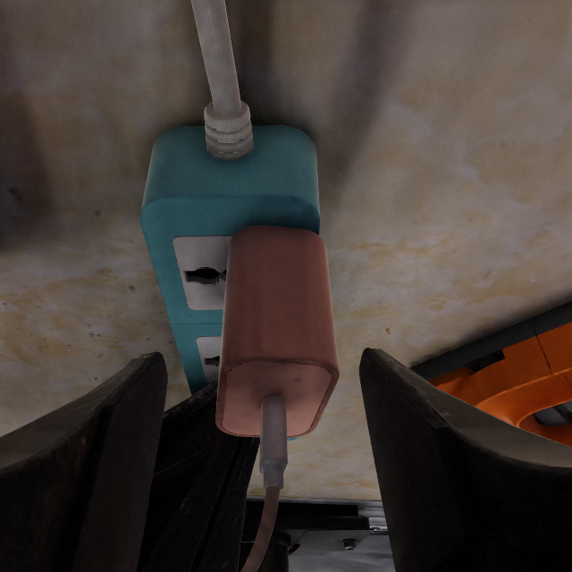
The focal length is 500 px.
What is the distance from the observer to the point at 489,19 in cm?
12.7

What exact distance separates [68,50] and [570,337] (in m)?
0.211

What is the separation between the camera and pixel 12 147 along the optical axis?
0.153 m

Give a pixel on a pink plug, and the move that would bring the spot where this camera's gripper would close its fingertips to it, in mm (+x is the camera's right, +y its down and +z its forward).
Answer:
(291, 387), offset (8, 7, -24)

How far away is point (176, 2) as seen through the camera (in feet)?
0.401

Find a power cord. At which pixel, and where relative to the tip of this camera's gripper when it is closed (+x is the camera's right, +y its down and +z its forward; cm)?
(216, 67), offset (-1.0, -6.9, -2.5)

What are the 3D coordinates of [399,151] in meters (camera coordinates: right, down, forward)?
(0.035, -0.042, 0.157)

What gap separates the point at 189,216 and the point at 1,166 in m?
0.070

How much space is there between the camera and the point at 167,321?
8.82 inches

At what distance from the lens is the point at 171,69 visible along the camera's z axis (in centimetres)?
13.5

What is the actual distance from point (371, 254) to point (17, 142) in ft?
0.411

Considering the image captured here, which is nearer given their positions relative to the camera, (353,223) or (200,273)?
(200,273)

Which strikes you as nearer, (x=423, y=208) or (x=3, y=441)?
(x=3, y=441)

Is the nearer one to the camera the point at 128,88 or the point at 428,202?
the point at 128,88

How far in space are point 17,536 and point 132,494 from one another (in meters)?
0.049

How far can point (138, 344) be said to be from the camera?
0.238 m

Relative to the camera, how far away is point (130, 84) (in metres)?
0.138

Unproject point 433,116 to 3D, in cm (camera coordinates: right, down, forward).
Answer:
(4.3, -5.0, 14.8)

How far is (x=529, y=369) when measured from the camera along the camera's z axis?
0.217 meters

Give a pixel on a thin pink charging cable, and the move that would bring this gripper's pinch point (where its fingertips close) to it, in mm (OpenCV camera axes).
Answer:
[267,524], offset (3, 34, -35)
